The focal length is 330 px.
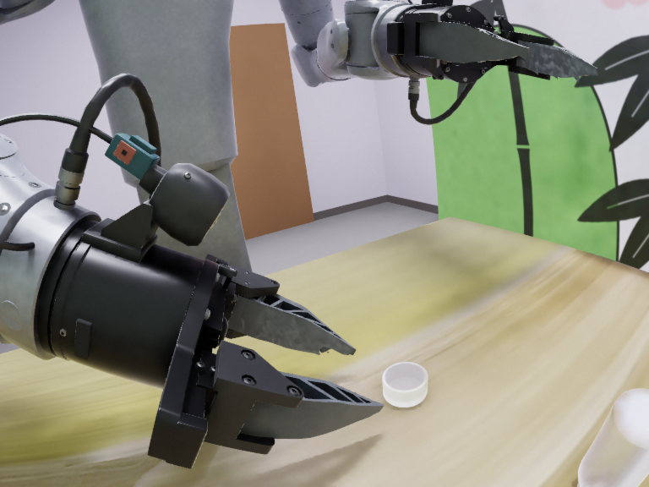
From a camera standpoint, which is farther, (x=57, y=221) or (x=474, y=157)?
(x=474, y=157)

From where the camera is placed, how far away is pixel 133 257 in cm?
11.9

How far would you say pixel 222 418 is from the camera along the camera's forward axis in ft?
0.350

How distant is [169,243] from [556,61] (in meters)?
0.430

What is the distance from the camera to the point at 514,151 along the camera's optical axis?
361 millimetres

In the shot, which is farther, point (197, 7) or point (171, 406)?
point (197, 7)

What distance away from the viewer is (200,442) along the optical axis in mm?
85

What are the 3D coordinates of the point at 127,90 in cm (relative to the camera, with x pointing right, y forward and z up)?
(-21.6, 29.3, 16.8)

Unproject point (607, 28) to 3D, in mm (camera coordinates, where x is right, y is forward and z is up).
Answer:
(269, 186, 204)

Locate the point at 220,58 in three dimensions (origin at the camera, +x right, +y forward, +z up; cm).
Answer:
(-12.2, 33.6, 21.6)

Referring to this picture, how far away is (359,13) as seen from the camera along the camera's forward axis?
0.305m

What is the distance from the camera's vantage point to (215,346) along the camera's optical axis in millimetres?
128

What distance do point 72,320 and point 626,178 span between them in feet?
1.432

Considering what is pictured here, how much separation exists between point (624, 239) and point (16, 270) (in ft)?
1.555

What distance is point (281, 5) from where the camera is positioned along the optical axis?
474 mm

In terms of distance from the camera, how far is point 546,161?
1.061 feet

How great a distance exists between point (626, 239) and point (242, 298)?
38.0 centimetres

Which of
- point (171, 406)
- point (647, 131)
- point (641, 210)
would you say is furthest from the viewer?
point (641, 210)

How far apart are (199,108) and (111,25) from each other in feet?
0.499

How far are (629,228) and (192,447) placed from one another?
407mm

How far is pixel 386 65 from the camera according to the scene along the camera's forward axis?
0.985ft

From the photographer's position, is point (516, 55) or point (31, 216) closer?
point (31, 216)

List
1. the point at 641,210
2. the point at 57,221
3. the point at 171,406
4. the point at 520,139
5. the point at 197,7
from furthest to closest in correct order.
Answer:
the point at 520,139 > the point at 197,7 > the point at 641,210 > the point at 57,221 > the point at 171,406
